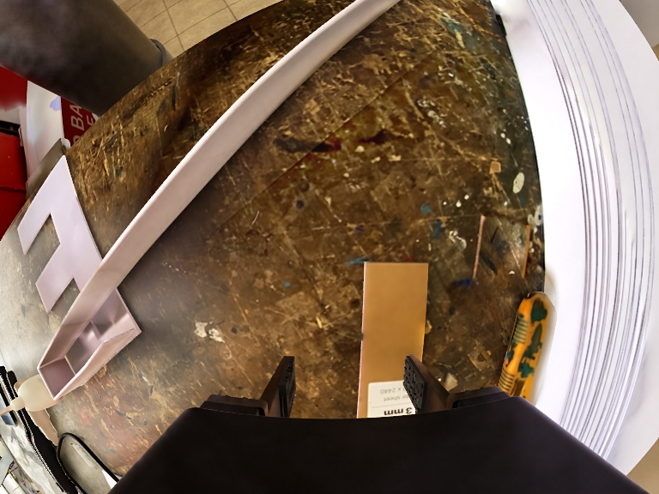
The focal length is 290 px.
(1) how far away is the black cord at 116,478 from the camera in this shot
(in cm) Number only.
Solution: 20.6
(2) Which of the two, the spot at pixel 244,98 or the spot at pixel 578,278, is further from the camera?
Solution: spot at pixel 578,278
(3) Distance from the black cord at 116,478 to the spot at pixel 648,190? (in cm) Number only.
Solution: 71.9
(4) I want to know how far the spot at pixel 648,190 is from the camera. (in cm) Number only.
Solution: 17.2
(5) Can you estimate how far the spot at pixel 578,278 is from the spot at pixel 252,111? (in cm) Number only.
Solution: 30.9
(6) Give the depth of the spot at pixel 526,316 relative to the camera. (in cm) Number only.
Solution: 18.6
